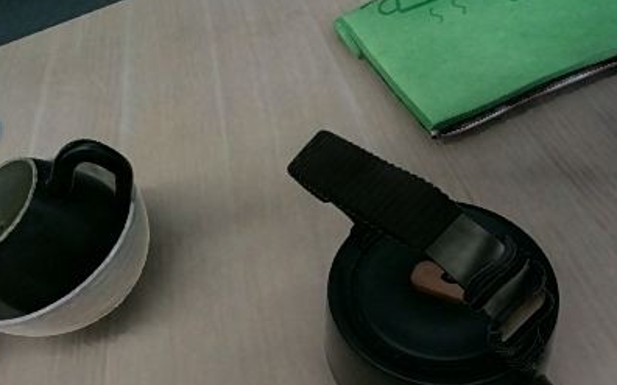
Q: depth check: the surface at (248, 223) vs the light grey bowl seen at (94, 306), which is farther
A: the surface at (248, 223)
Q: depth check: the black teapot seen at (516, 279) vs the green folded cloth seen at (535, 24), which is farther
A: the green folded cloth
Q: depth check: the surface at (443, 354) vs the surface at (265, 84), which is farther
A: the surface at (265, 84)
